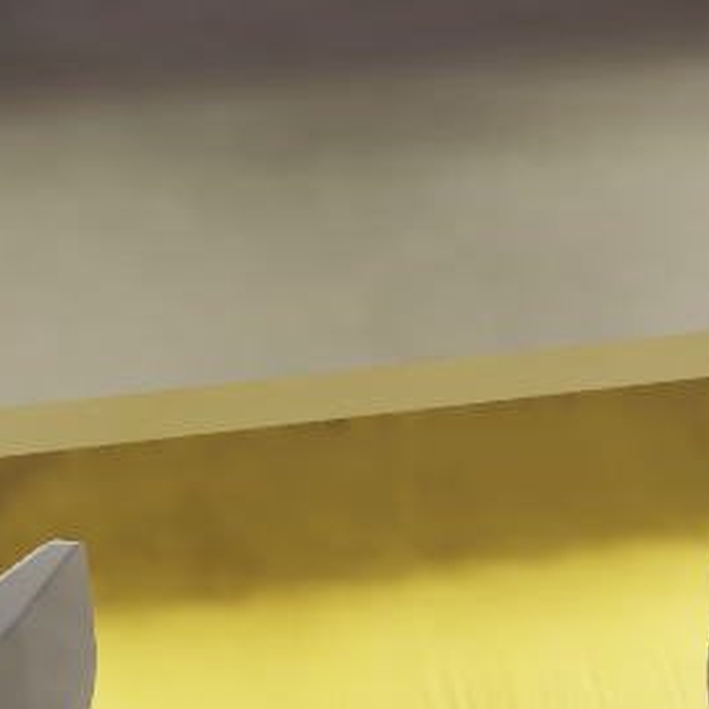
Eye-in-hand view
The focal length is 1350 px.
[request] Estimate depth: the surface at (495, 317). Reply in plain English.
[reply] Looks like 10.4 inches.
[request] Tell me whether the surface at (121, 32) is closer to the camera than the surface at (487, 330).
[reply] no
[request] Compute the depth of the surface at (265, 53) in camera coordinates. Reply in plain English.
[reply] Roughly 12.7 inches from the viewpoint.
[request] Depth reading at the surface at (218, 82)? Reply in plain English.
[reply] The camera is 12.4 inches from the surface at (218, 82).
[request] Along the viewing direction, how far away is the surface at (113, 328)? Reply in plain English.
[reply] Somewhere near 10.4 inches.
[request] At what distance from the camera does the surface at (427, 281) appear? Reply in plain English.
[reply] That's 10.7 inches.
